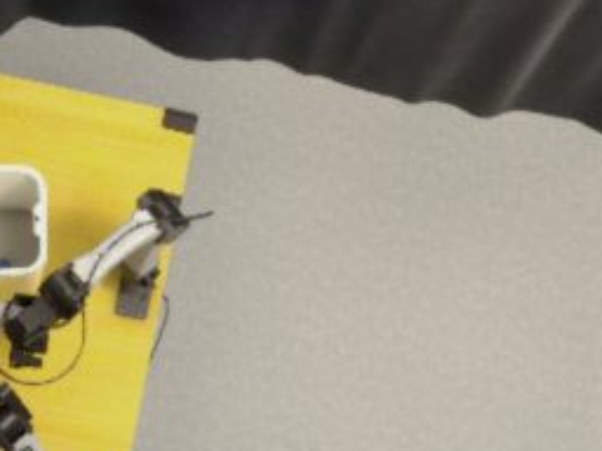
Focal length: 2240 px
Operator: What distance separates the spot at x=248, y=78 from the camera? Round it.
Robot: approx. 5.6 meters
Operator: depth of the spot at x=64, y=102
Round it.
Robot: approx. 4.7 meters
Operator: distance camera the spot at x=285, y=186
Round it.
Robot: approx. 5.5 meters
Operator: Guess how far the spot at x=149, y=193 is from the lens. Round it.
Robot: approx. 4.2 meters
